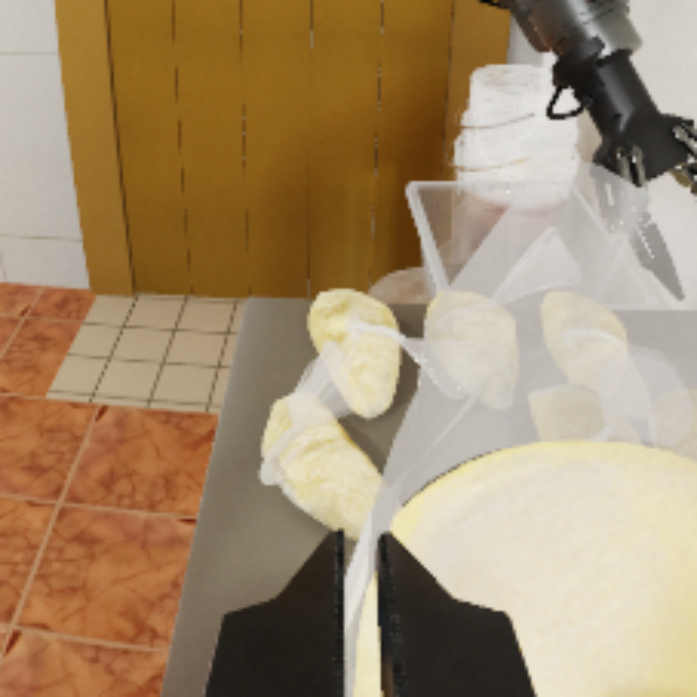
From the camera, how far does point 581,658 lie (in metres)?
0.155

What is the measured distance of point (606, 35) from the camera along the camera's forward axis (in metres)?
0.529

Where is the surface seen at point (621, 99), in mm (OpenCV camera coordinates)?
(199, -175, 540)

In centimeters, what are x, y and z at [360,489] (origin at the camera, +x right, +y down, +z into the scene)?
(0.9, 10.0, 56.3)

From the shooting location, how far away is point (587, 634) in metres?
0.158

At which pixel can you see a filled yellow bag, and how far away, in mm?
[327,492], 563 mm

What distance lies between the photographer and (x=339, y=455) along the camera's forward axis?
57.4 centimetres

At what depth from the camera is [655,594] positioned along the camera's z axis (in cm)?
16.2

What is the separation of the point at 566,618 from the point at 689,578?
0.030m

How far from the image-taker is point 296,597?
0.090 meters

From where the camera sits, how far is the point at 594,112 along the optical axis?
1.832ft

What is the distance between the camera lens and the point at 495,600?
0.550 ft
